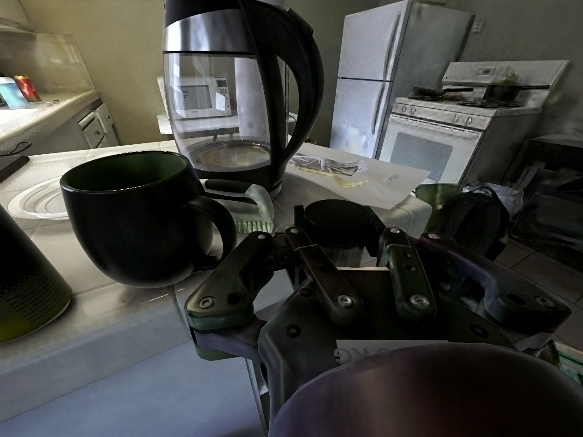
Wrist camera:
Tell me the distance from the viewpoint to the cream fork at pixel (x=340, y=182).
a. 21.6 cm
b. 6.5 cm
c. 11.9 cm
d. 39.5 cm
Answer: d
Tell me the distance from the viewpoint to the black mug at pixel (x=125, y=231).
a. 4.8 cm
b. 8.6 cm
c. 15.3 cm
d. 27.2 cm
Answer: c
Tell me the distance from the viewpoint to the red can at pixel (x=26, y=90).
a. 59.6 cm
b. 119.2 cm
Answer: b
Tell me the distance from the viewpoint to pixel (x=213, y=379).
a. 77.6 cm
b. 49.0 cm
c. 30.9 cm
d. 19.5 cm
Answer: c
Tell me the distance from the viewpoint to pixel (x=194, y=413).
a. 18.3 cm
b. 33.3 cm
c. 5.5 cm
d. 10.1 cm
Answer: b
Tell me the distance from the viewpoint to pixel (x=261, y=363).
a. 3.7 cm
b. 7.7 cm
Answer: b
